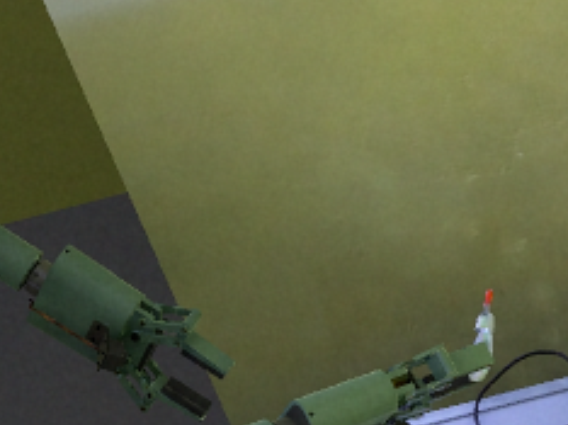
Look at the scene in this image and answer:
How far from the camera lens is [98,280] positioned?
447.4 centimetres

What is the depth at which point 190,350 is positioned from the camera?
14.659 ft

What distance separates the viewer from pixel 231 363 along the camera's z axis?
4476 mm

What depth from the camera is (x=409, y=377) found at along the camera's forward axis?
4125 millimetres

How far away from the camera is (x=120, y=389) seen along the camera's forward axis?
602.0cm

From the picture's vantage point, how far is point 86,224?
247.80 inches

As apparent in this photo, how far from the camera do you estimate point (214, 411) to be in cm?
593.1

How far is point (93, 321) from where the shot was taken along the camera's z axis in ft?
14.71

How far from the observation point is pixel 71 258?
4479 millimetres

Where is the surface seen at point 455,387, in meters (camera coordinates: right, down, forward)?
(0.159, 0.162, 4.183)
